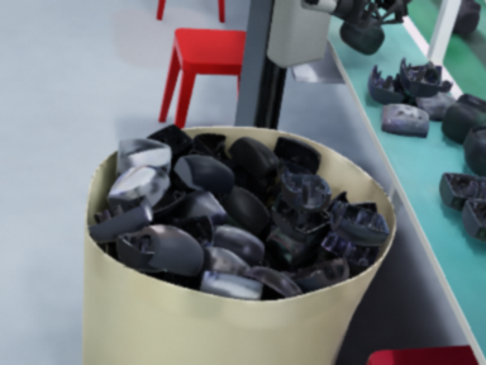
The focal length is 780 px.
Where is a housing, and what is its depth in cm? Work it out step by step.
Position in the image: (171, 242)
Opposite edges: (165, 271), (175, 227)
Apparent span = √((175 - 165)² + (271 - 227)²) = 45 px
Physical span ≈ 9.7 cm
Depth = focal length × physical span / apparent span = 780 × 9.7 / 45 = 168.1 cm
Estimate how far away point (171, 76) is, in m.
3.032
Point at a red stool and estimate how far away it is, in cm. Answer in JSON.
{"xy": [189, 55], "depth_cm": 277.1}
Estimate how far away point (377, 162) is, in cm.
320.3
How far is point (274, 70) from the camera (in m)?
2.409
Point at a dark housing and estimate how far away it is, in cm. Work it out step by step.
Position in the image: (414, 124)
Opposite edges: (379, 118), (428, 122)
Apparent span = √((428 - 379)² + (122 - 118)²) = 49 px
Physical span ≈ 12.6 cm
Depth = focal length × physical span / apparent span = 780 × 12.6 / 49 = 200.6 cm
